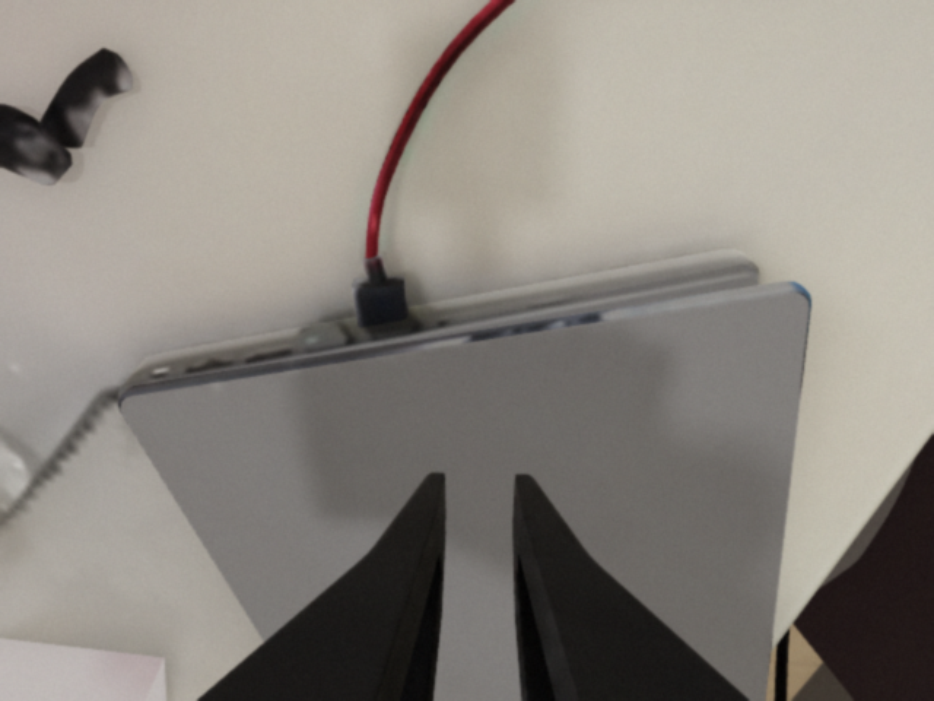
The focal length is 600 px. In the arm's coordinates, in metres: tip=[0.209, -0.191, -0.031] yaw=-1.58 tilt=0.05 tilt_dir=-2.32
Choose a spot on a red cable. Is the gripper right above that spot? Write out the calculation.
Red cable: at (418, 105)
Spot straight below the gripper: (472, 340)
Offset right in the image ≈ -0.015 m
Offset up in the image ≈ 0.058 m
Image right, in the arm's axes = (cos(yaw), sin(yaw)) = (cos(-1.58), sin(-1.58)) = (-0.009, -1.000)
Image up, in the arm's axes = (-sin(yaw), cos(yaw)) = (1.000, -0.009)
Move = offset right × image right + offset up × image up = -0.015 × (-0.009, -1.000) + 0.058 × (1.000, -0.009) = (0.058, 0.014) m
Target = tip + move = (0.209, -0.191) + (0.058, 0.014) = (0.267, -0.177) m
Length of the move = √(0.058² + 0.014²) = 0.060 m
Lined up (within 0.02 m)? 0.060 ≥ 0.02, so no
